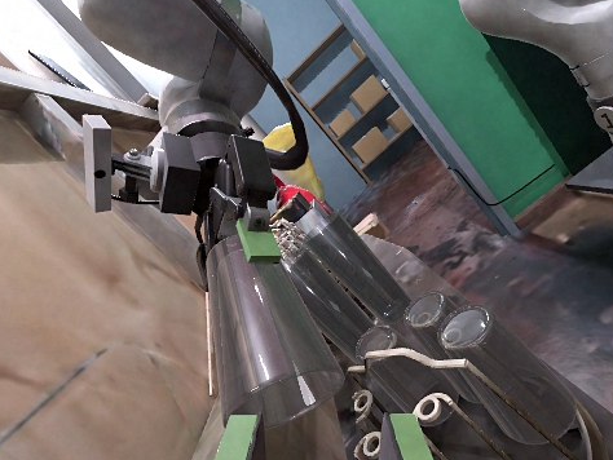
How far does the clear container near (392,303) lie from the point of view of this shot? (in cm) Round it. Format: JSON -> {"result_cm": 63}
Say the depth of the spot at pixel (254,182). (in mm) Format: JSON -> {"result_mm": 246}
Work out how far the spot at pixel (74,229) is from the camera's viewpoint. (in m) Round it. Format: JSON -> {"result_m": 0.54}
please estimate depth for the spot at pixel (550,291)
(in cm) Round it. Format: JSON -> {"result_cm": 104}
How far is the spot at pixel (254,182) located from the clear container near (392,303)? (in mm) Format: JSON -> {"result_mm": 471}
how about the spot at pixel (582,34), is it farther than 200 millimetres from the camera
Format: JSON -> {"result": true}
